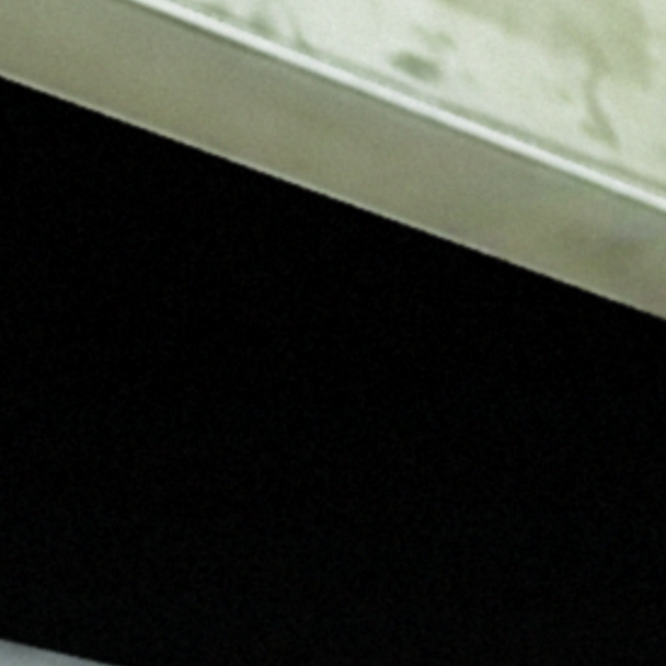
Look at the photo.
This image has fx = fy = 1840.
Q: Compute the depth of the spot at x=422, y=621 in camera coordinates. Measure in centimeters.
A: 106.2 cm
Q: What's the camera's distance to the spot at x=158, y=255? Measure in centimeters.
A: 78.8 cm
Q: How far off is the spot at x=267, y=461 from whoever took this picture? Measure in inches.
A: 36.3 in
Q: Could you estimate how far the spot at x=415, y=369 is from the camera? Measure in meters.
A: 0.856 m
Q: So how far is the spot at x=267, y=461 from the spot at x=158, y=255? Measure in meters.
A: 0.171 m
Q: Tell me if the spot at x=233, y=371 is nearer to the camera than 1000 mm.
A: yes
